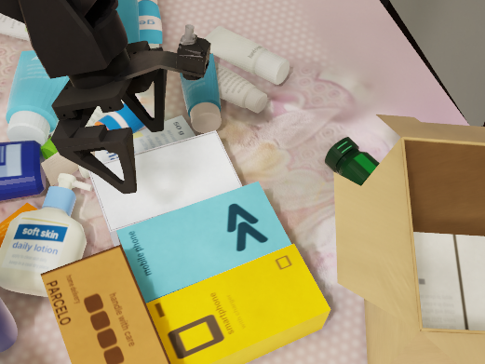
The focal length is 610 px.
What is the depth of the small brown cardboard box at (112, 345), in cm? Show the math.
True size ≈ 8.0 cm
Endpoints: (70, 361), (156, 329)
Size in the image = √((156 − 70)² + (361 − 329)²) = 92 px
Distance from the camera = focal length × true size / size in the image = 610 × 8.0 / 92 = 53.0 cm
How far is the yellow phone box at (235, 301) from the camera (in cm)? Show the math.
True size ≈ 10.0 cm
Endpoints: (224, 272), (258, 357)
Size in the image = √((258 − 224)² + (357 − 272)²) = 92 px
Distance from the camera = focal length × true size / size in the image = 610 × 10.0 / 92 = 66.3 cm
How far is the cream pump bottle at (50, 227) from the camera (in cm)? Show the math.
True size ≈ 14.7 cm
Endpoints: (25, 293), (71, 175)
Size in the image = √((71 − 25)² + (293 − 175)²) = 127 px
Distance from the camera = focal length × true size / size in the image = 610 × 14.7 / 127 = 70.6 cm
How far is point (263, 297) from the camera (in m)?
0.64
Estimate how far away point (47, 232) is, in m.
0.67
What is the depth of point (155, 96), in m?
0.63
